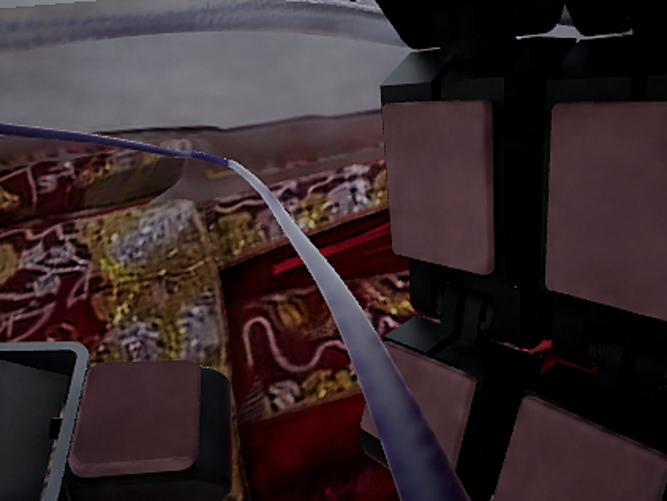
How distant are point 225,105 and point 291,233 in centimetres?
36.3

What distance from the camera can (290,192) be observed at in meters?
0.42

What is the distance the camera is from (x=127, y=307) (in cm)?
35.8

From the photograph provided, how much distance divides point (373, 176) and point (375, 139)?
13.4 centimetres

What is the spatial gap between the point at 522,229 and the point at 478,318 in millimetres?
21

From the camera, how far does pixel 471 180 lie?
0.09m

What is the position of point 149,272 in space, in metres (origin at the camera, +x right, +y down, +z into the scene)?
(-0.118, 0.015, 0.370)

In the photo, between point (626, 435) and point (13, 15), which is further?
point (13, 15)

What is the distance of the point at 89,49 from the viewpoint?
0.45 meters

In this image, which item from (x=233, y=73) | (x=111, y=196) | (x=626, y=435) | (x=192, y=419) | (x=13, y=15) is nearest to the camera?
(x=626, y=435)

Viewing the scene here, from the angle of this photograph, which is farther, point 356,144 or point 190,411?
point 356,144

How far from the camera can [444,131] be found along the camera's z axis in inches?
3.60

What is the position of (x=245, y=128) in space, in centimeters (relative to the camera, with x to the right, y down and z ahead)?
(-7.9, -11.1, 51.5)

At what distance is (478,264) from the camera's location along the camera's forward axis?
9.3 cm

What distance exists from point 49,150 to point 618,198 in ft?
1.65

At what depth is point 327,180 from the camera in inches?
17.01

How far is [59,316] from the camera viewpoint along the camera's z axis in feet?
1.15

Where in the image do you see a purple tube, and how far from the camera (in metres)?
(432, 492), 0.036 metres
